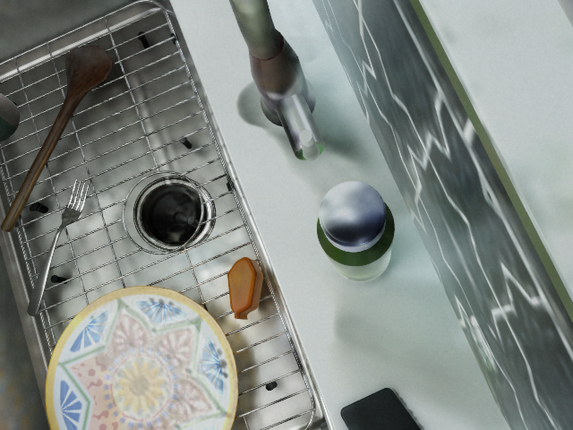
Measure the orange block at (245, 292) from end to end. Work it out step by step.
Physical size ≈ 8.5 cm
Edge pixels: (245, 257), (245, 319)
Size in pixels = 319 − 257 = 62 px
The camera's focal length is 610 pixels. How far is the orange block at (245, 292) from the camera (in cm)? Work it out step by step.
Depth = focal length × physical size / size in pixels = 610 × 8.5 / 62 = 83.6 cm
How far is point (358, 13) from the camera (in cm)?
41.7
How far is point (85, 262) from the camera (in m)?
0.900
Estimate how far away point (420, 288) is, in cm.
57.6
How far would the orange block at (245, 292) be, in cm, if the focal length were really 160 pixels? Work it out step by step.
Depth = focal length × physical size / size in pixels = 160 × 8.5 / 62 = 21.9 cm
